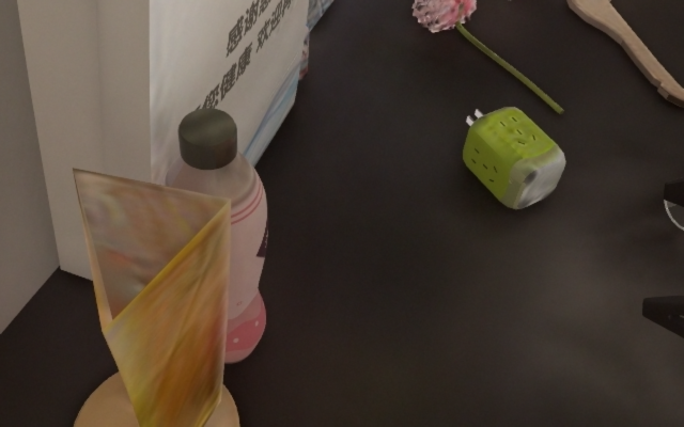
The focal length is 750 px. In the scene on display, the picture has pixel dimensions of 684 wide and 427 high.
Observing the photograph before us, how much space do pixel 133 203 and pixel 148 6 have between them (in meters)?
0.092

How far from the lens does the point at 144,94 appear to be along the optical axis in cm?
38.5

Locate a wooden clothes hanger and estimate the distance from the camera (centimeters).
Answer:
(605, 16), 82.9 centimeters

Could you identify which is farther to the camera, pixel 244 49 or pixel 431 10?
pixel 431 10

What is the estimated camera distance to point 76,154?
0.465 metres

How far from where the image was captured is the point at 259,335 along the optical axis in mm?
517

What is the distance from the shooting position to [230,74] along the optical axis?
480 millimetres

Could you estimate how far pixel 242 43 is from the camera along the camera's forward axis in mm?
476

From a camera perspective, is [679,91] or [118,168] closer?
[118,168]

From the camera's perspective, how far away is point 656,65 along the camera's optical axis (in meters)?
0.779

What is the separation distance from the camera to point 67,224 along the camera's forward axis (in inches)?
20.61

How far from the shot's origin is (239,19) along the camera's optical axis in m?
0.454

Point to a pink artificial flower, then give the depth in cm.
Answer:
(428, 15), 78.9 cm

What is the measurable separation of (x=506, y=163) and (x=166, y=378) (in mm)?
350

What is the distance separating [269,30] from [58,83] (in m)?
0.162

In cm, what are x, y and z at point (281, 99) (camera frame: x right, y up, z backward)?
(-5.3, 10.0, -65.2)

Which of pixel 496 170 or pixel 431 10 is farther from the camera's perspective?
pixel 431 10

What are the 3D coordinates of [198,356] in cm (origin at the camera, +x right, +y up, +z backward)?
(-7.7, -7.7, -40.1)

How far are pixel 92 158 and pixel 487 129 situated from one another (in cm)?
32.5
